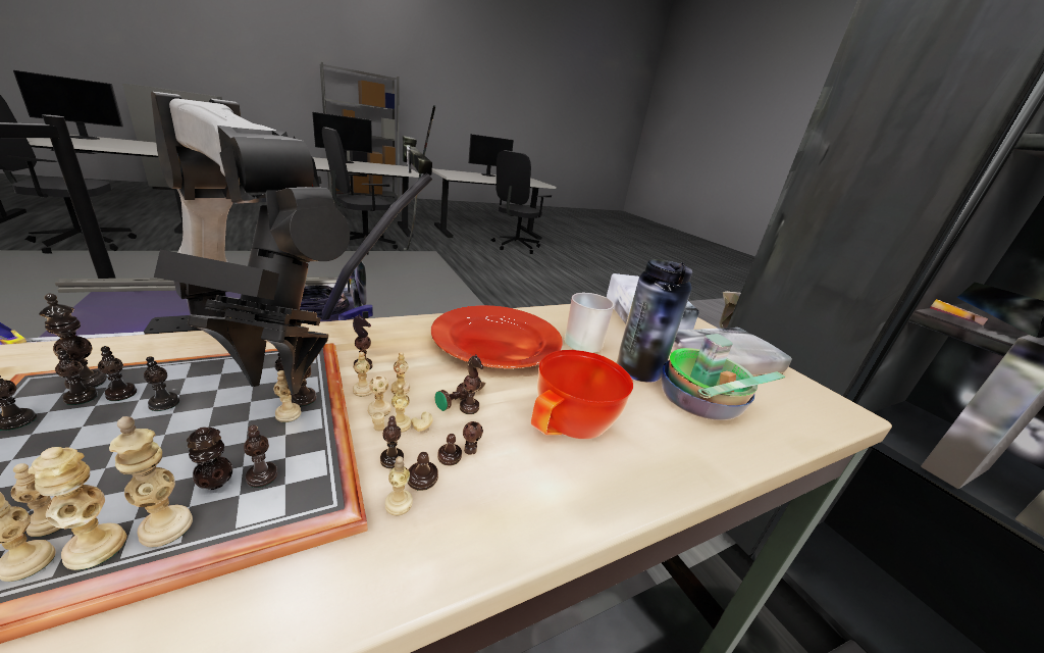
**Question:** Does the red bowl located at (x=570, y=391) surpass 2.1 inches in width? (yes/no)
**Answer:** yes

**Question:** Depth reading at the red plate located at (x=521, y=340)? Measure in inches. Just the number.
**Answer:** 32.0

